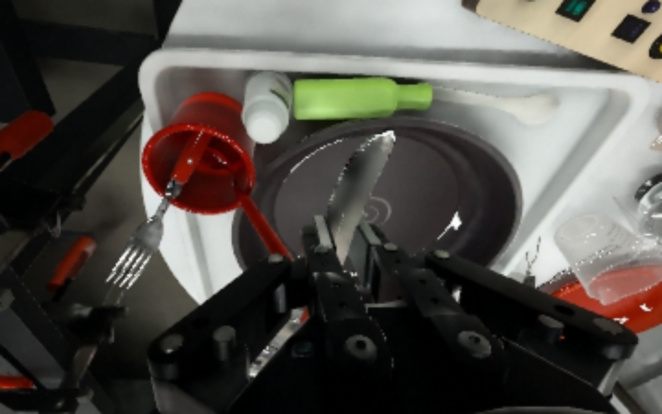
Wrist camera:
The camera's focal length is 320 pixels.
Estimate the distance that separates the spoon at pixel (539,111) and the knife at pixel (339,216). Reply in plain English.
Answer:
About 286 millimeters apart.
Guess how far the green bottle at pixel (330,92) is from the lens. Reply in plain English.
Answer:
It's 259 millimeters away.
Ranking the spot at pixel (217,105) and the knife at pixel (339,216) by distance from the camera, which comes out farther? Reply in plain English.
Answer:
That would be the spot at pixel (217,105).
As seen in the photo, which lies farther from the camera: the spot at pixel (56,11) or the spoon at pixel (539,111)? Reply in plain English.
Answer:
The spot at pixel (56,11) is further away.
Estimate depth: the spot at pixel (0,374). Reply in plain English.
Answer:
Looks like 307 millimeters.
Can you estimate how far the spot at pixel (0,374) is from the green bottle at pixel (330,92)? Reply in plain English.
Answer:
About 453 millimeters, straight-line.
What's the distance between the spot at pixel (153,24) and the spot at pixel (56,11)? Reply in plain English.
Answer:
It's about 264 millimeters.
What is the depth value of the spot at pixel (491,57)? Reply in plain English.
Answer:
Its depth is about 302 millimeters.
